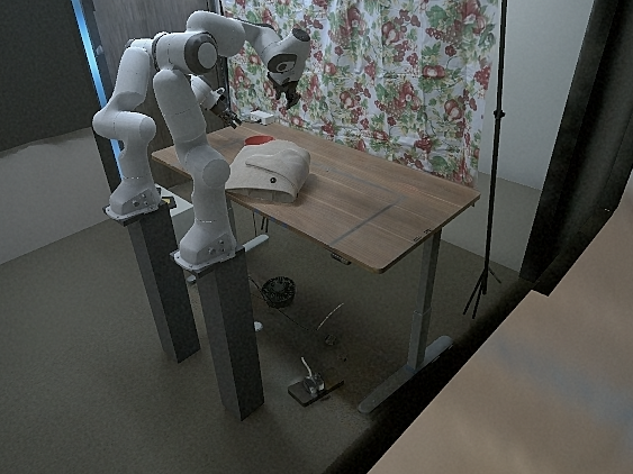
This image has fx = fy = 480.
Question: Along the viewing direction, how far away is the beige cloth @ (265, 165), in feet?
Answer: 6.5 ft

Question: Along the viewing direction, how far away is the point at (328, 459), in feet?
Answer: 6.4 ft

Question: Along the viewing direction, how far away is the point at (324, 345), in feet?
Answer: 8.2 ft

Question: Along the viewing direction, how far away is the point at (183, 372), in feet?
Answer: 7.8 ft

